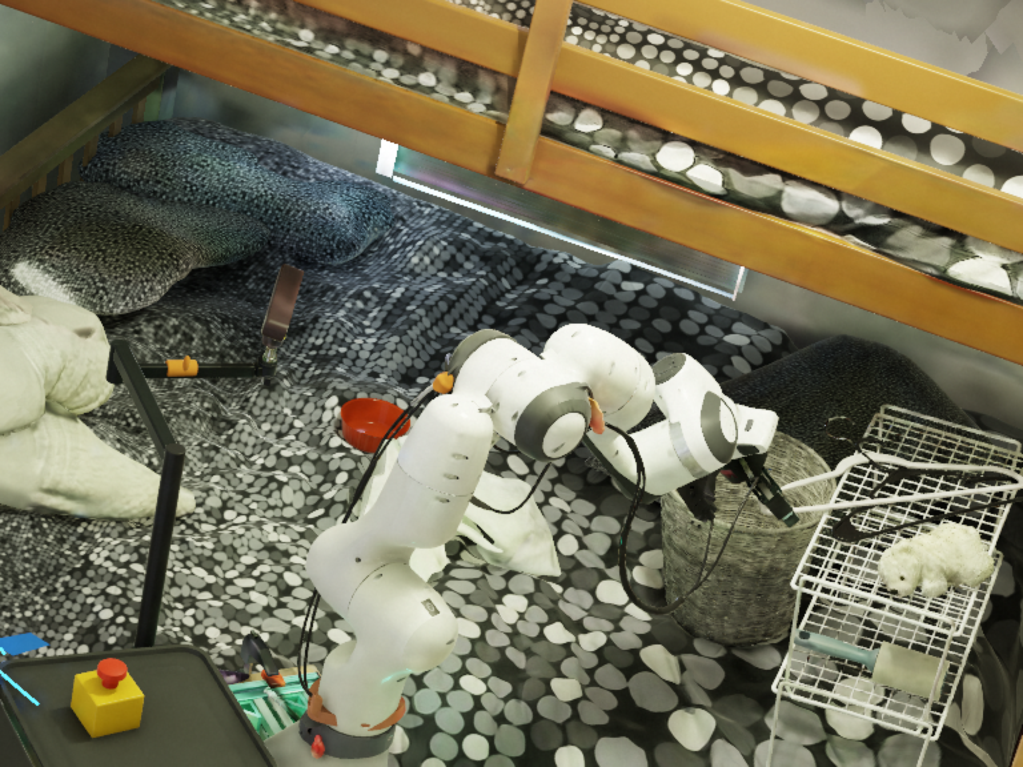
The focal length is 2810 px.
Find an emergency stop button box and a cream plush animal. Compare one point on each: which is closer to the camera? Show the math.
Emergency stop button box: at (104, 710), depth ≈ 362.4 cm
Cream plush animal: at (925, 554), depth ≈ 401.9 cm
Depths: 362.4 < 401.9
Closer to the camera: emergency stop button box
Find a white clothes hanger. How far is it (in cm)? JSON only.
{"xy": [901, 462], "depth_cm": 431.9}
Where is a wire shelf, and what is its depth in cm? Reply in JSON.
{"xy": [971, 601], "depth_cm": 403.6}
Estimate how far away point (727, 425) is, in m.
3.937
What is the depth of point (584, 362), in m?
3.650
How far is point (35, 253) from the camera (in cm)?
487.0
